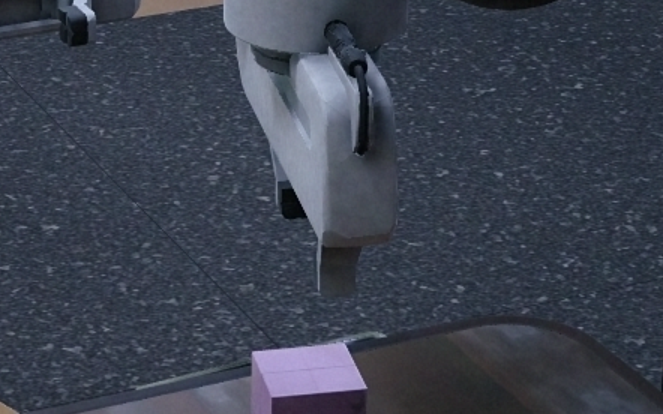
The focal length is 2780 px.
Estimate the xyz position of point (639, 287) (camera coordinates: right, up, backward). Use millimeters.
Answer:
(348, -91, -3154)

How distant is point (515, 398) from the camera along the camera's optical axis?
58.77 inches

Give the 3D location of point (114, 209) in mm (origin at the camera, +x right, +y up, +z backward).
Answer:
(-258, -3, -3313)

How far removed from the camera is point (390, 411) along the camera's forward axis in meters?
1.476

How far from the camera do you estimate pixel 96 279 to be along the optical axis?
3.142 meters

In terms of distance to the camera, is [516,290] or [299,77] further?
[516,290]

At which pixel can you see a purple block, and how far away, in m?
[308, 395], 1.389 m

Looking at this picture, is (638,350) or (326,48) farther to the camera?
(638,350)

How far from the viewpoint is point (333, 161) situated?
1255 millimetres

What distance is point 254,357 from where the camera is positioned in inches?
56.03

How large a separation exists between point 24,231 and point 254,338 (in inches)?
14.83

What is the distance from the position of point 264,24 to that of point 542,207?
2072 mm

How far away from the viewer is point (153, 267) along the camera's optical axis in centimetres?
317.3

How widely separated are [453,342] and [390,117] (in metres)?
0.317

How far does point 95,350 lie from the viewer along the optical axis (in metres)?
2.988

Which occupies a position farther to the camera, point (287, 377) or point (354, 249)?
point (287, 377)

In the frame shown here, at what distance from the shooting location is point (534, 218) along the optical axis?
3315 millimetres

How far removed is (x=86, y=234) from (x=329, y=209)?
6.585 feet
